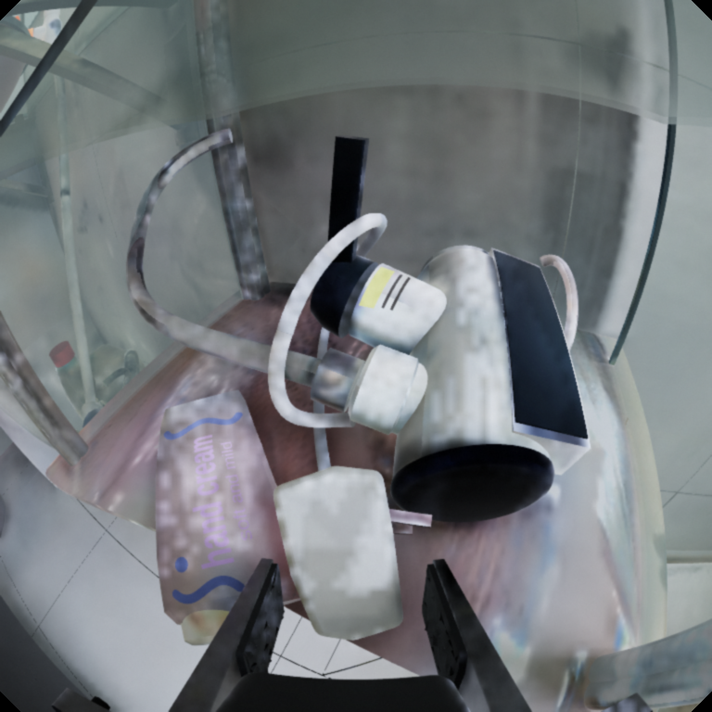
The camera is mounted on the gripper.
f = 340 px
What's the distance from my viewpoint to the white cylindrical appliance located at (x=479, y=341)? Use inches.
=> 5.0 in.
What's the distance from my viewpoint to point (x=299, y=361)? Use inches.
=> 5.7 in.
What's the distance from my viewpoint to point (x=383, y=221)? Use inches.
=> 5.9 in.
